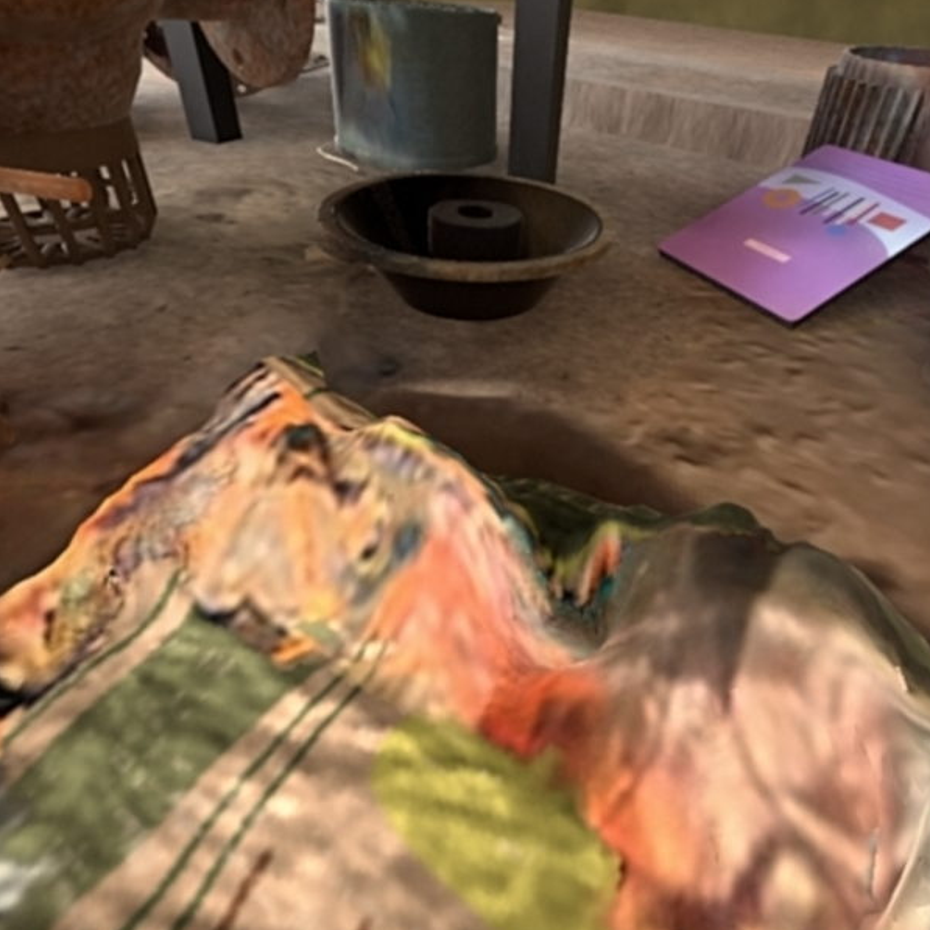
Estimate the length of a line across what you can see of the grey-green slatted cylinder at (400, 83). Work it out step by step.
Physical span: about 20.8 cm
Opposite edges: (332, 83), (496, 83)
Apparent span = 496 - 332 = 164 px
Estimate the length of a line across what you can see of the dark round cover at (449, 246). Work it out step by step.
Physical span: about 19.0 cm
Opposite edges: (332, 246), (613, 246)
Apparent span = 613 - 332 = 281 px
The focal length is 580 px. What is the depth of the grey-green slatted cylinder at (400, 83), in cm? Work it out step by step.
Depth = focal length * physical span / apparent span = 580 * 20.8 / 164 = 73.6 cm
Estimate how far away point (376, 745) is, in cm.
19.2
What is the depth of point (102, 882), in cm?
15.8
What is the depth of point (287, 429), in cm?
26.1
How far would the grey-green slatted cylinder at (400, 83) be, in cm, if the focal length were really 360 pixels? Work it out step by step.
Depth = focal length * physical span / apparent span = 360 * 20.8 / 164 = 45.7 cm
